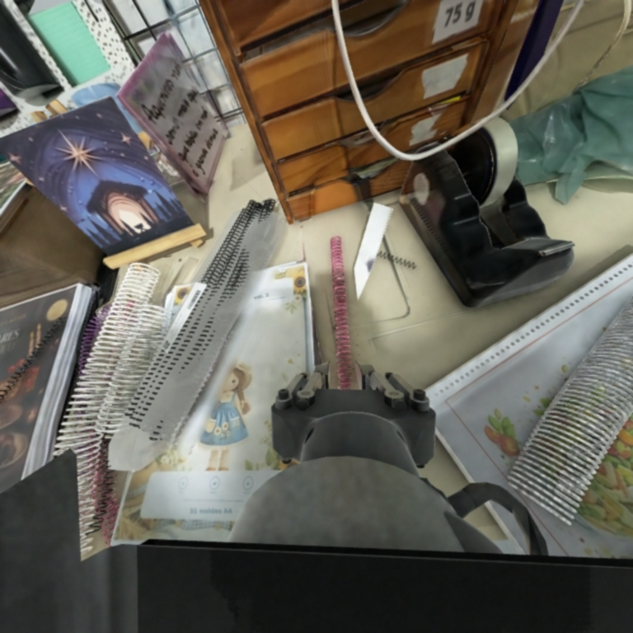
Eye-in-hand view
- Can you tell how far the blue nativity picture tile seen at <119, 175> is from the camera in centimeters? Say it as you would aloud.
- Twenty-eight centimetres.
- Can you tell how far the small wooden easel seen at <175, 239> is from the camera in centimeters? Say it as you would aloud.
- Thirty-four centimetres.
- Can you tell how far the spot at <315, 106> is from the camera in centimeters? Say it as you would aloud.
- Twenty-three centimetres.
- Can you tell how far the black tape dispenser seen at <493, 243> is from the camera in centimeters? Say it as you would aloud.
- Twenty-four centimetres.
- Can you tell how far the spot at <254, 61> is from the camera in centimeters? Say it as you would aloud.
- Nineteen centimetres.
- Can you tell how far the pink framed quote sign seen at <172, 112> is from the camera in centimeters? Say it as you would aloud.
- Thirty-seven centimetres.
